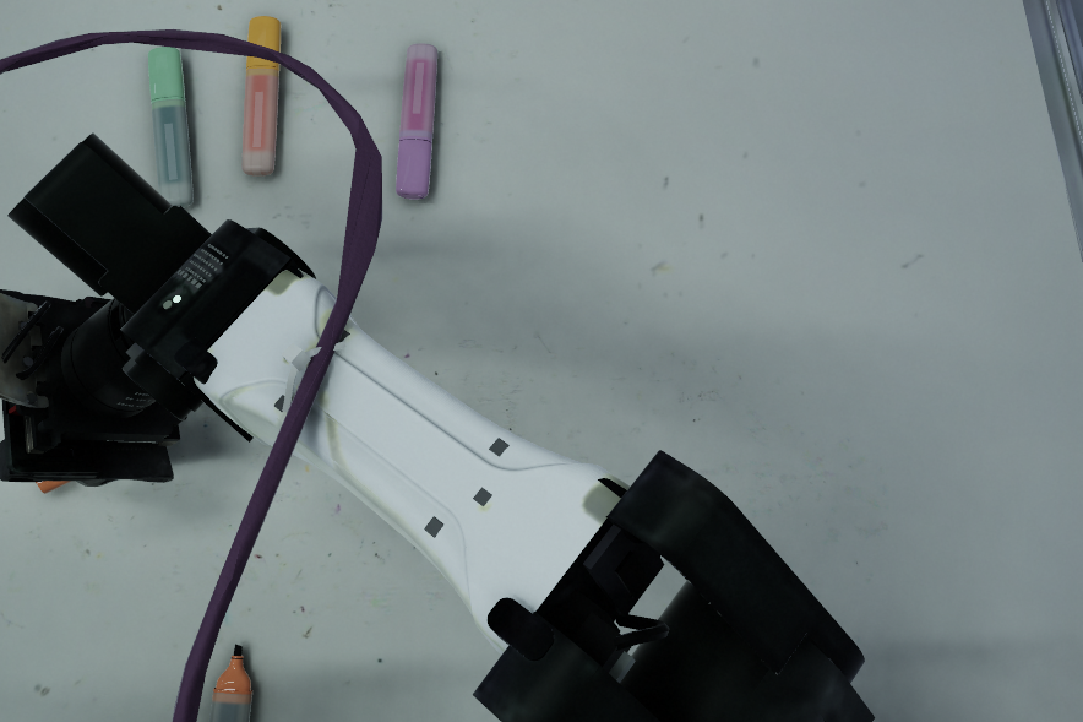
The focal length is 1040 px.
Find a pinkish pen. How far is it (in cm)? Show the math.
Location: (260, 88)
Endpoints: (257, 176), (262, 66)
Apparent span = √((262 − 257)² + (176 − 66)²) = 110 px
Physical span ≈ 8.2 cm
Distance from the camera = focal length × physical span / apparent span = 1040 × 8.2 / 110 = 77.5 cm
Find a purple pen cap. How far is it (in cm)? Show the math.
Location: (412, 183)
Endpoints: (411, 199), (415, 140)
Apparent span = √((415 − 411)² + (199 − 140)²) = 59 px
Physical span ≈ 4.3 cm
Distance from the camera = focal length × physical span / apparent span = 1040 × 4.3 / 59 = 75.8 cm
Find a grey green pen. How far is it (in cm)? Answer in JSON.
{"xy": [174, 166], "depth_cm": 72.1}
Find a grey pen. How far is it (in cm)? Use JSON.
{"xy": [230, 710], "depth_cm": 62.1}
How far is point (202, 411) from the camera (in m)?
0.688
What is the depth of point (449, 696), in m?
0.641
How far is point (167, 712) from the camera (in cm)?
63.4
